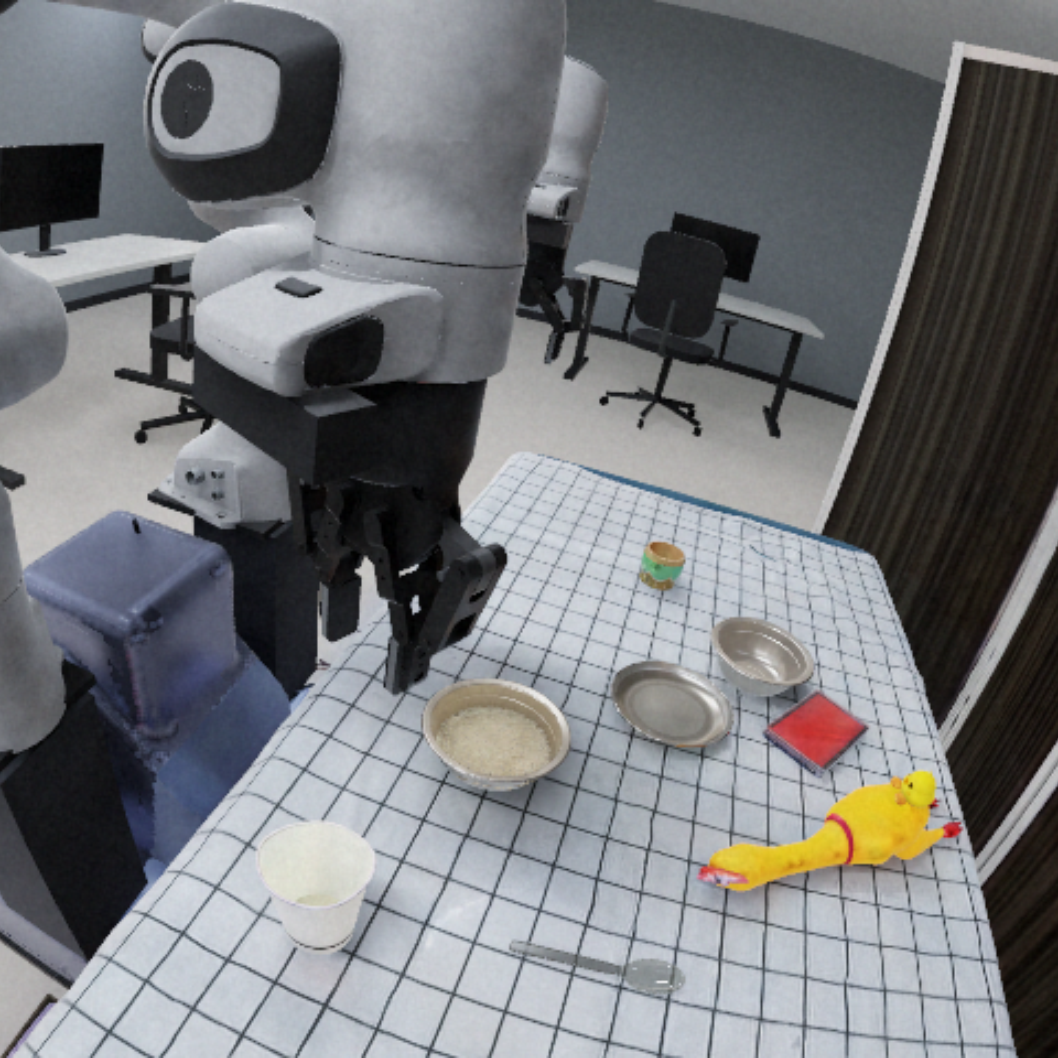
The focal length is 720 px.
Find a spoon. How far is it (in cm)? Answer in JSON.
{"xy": [664, 970], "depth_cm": 46.4}
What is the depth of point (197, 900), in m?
0.44
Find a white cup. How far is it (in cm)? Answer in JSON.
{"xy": [327, 876], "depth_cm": 46.7}
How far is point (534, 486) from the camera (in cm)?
120.7
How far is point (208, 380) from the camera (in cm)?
26.1
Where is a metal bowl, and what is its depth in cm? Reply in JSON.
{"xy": [523, 695], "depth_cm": 67.3}
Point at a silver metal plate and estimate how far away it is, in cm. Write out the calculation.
Location: (677, 719)
Edge pixels: (611, 684), (732, 725)
Span in pixels = sqrt((732 - 611)^2 + (725 - 684)^2) = 128 px
Physical span ≈ 14.1 cm
Depth = focal length * physical span / span in pixels = 720 * 14.1 / 128 = 79.3 cm
